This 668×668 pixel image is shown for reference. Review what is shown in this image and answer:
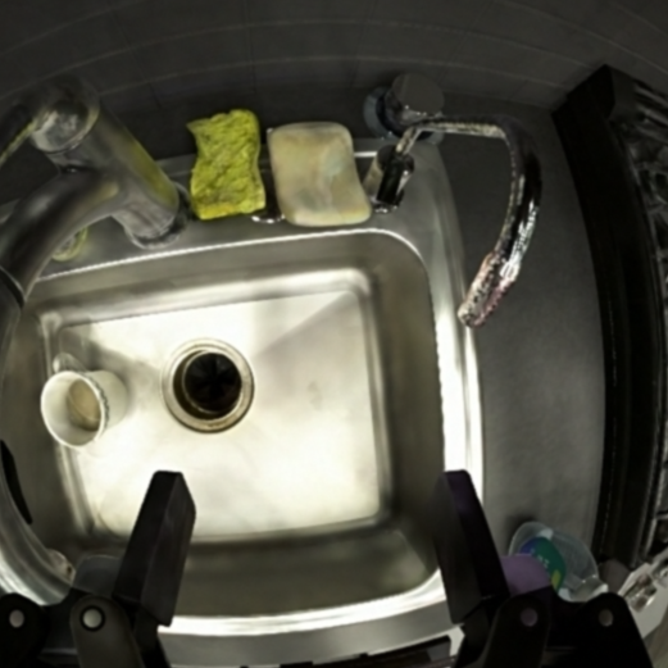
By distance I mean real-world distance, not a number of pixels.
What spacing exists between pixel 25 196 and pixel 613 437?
65.6 cm

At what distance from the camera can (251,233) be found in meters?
0.299

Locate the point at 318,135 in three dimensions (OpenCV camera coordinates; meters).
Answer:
(-0.011, -0.166, 0.277)

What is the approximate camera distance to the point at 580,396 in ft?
1.147

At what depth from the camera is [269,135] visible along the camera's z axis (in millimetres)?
280

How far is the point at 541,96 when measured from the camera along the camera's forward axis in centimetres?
33.1

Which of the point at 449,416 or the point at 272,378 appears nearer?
the point at 449,416

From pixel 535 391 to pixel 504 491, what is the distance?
0.356ft

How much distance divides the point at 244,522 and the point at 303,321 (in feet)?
0.876

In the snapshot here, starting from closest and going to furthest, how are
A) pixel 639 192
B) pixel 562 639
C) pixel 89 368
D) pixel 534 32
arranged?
pixel 562 639, pixel 534 32, pixel 639 192, pixel 89 368

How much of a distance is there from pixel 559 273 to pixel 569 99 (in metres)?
0.217

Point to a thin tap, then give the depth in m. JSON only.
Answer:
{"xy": [521, 207], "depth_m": 0.086}

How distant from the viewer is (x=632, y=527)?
0.293 meters

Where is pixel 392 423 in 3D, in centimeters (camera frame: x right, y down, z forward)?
(7.2, 10.9, 43.4)

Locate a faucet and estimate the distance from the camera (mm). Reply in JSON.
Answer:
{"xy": [137, 183], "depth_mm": 197}

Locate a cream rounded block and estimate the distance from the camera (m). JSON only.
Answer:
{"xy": [301, 158], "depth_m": 0.275}

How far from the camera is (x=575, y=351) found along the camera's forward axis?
34.9cm

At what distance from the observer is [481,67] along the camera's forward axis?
0.937ft

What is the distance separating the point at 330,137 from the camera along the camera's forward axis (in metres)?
0.280

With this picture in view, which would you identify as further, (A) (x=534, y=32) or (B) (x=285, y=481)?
(B) (x=285, y=481)

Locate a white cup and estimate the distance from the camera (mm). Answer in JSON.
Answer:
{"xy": [81, 396], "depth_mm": 350}

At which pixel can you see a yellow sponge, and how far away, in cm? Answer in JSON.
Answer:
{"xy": [231, 144], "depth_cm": 27.8}
